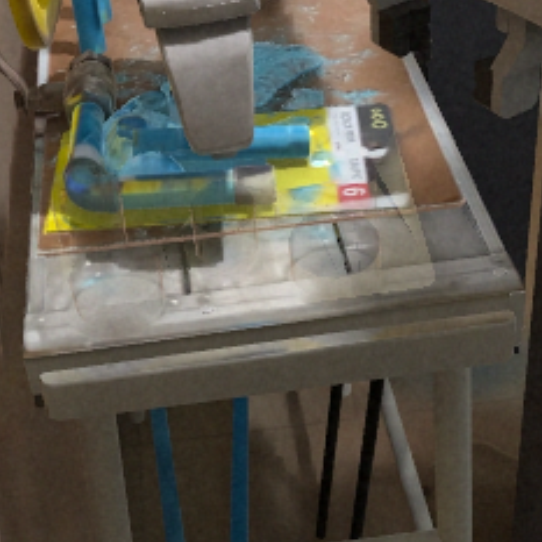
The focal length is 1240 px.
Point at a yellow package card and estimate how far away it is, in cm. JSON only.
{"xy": [305, 177], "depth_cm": 75.6}
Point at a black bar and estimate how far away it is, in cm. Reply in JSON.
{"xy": [368, 457], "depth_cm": 122.5}
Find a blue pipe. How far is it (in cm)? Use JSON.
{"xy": [87, 143], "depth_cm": 81.2}
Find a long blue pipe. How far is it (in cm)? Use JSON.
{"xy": [168, 482], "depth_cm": 136.8}
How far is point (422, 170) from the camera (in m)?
0.81
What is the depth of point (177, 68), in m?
0.67
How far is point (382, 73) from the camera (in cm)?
91.3
